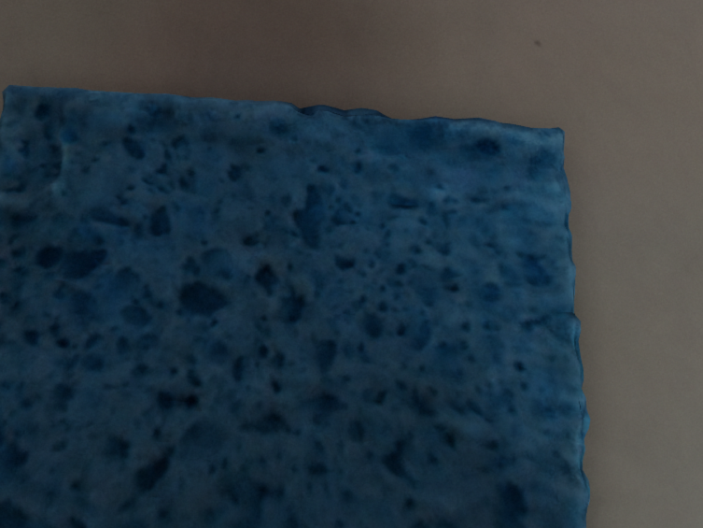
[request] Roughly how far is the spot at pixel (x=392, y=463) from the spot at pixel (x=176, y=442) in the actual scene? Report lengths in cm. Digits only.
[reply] 2.5
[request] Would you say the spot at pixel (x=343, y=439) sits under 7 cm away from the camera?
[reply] no
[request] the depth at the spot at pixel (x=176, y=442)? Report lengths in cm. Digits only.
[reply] 9.6
